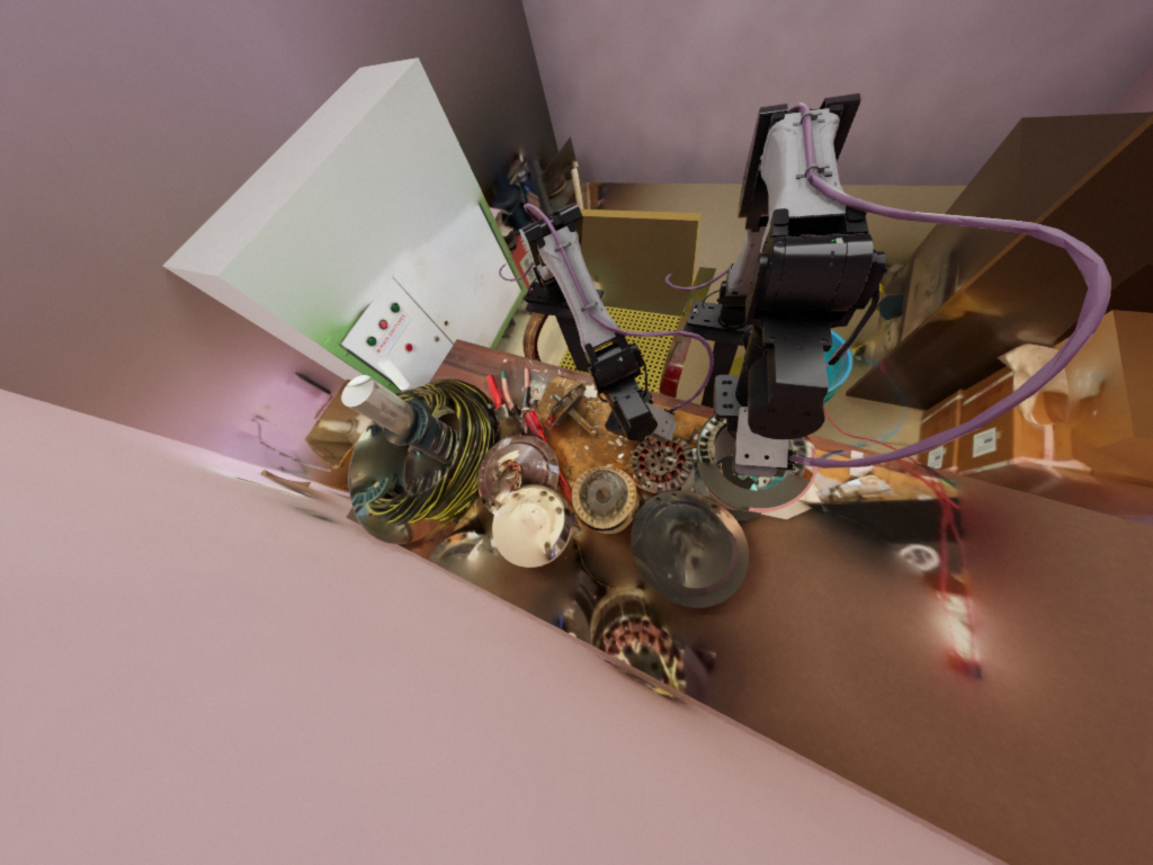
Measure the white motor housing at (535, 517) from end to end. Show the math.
Actual size ≈ 16.0 cm
Edge pixels: (513, 564), (551, 487)
Size in the image = √((551 - 513)² + (564 - 487)²) = 86 px
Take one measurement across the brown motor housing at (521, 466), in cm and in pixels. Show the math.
Actual size ≈ 18.9 cm
Edge pixels: (477, 484), (554, 454)
Size in the image = √((554 - 477)² + (484 - 454)²) = 83 px
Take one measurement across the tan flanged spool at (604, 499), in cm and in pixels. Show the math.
Actual size ≈ 12.4 cm
Edge pixels: (594, 530), (615, 468)
Size in the image = √((615 - 594)² + (530 - 468)²) = 65 px
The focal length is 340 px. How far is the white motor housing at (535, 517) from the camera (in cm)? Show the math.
Depth = focal length × actual size / size in the image = 340 × 16.0 / 86 = 63.3 cm
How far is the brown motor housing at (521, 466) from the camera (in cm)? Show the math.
Depth = focal length × actual size / size in the image = 340 × 18.9 / 83 = 77.4 cm
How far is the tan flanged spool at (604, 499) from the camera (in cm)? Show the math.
Depth = focal length × actual size / size in the image = 340 × 12.4 / 65 = 64.9 cm
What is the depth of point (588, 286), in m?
0.522
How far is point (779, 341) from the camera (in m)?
0.287
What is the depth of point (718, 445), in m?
0.589
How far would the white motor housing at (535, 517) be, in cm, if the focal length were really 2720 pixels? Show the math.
Depth = focal length × actual size / size in the image = 2720 × 16.0 / 86 = 506.0 cm
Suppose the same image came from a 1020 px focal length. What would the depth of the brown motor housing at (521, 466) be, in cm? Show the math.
Depth = focal length × actual size / size in the image = 1020 × 18.9 / 83 = 232.3 cm
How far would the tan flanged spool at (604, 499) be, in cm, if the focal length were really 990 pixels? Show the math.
Depth = focal length × actual size / size in the image = 990 × 12.4 / 65 = 188.9 cm
